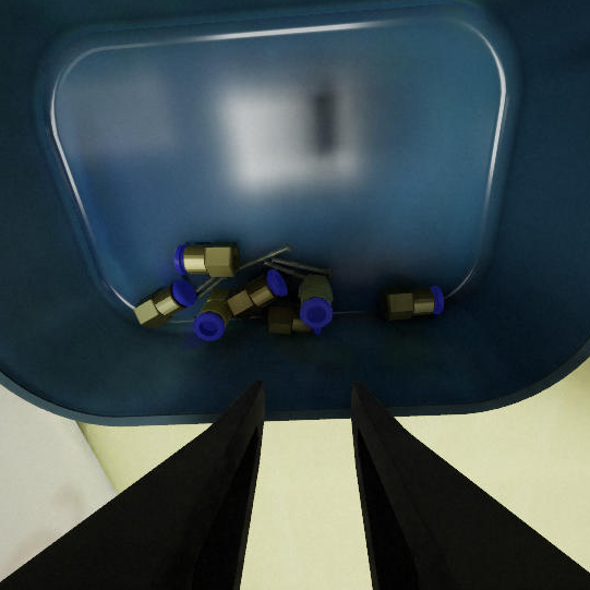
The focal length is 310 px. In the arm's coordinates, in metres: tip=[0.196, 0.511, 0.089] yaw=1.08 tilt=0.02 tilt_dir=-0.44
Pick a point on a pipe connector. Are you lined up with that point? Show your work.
Pipe connector: at (311, 300)
Going straight down, the gripper lands at: (308, 296)
Offset right in the image ~ 0.002 m
Offset up in the image ~ 0.016 m
Image right, in the arm's axes = (cos(yaw), sin(yaw)) = (cos(1.08), sin(1.08)) = (0.471, 0.882)
Image up, in the arm's axes = (-sin(yaw), cos(yaw)) = (-0.882, 0.471)
Move = offset right * image right + offset up * image up = 0.002 * (0.471, 0.882) + 0.016 * (-0.882, 0.471) = (-0.013, 0.009) m
Target = tip + move = (0.196, 0.511) + (-0.013, 0.009) = (0.183, 0.520) m
Length of the move = sqrt((-0.013)**2 + 0.009**2) = 0.016 m
Lined up (within 0.02 m)? 0.016 < 0.02, so yes
